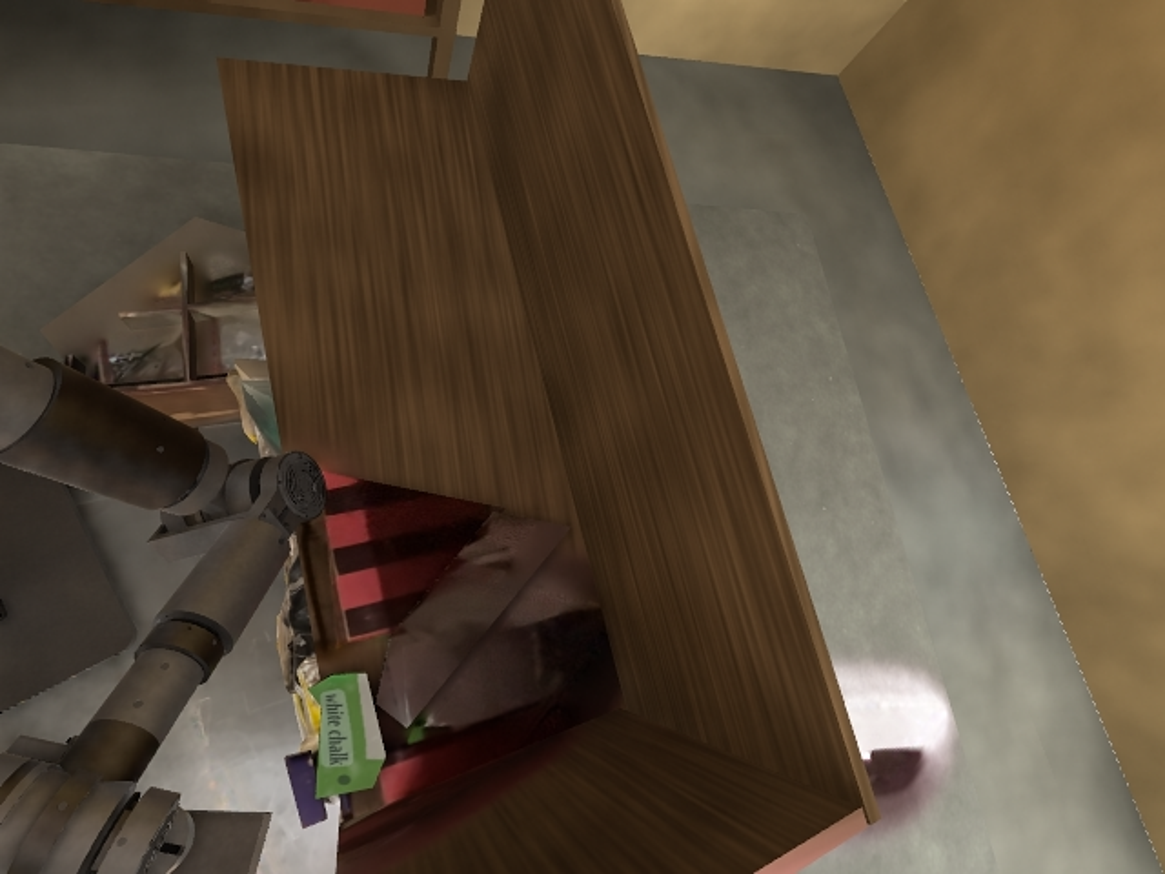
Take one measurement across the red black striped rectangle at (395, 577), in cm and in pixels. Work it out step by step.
Actual span ≈ 19.3 cm
Endpoints: (384, 635), (413, 489)
Apparent span = √((413 - 384)² + (635 - 489)²) = 149 px
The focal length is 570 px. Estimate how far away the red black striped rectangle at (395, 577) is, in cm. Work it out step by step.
Distance = focal length × actual span / apparent span = 570 × 19.3 / 149 = 73.8 cm
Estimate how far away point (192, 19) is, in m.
1.45
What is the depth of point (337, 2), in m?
1.24
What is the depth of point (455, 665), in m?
0.75
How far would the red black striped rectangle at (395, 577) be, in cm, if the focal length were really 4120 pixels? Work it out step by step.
Distance = focal length × actual span / apparent span = 4120 × 19.3 / 149 = 533.7 cm
